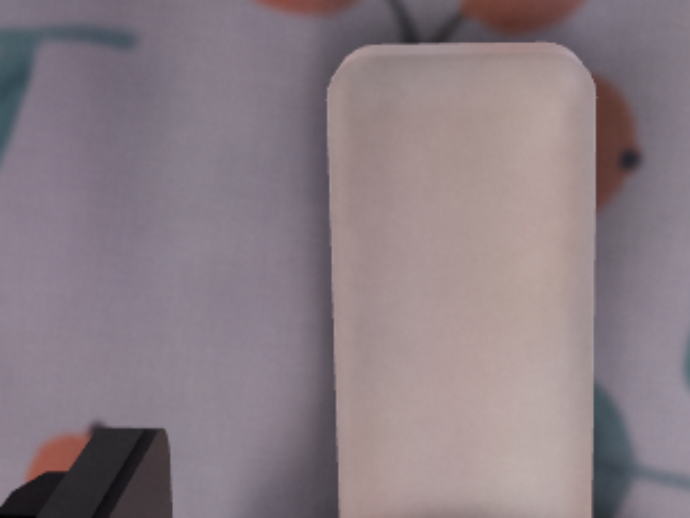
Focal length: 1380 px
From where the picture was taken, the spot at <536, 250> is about seven inches away.
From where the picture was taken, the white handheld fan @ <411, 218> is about seven inches away.
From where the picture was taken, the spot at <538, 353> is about seven inches away.
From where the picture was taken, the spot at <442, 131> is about seven inches away.
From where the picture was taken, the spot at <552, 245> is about seven inches away.
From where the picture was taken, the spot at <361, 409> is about seven inches away.
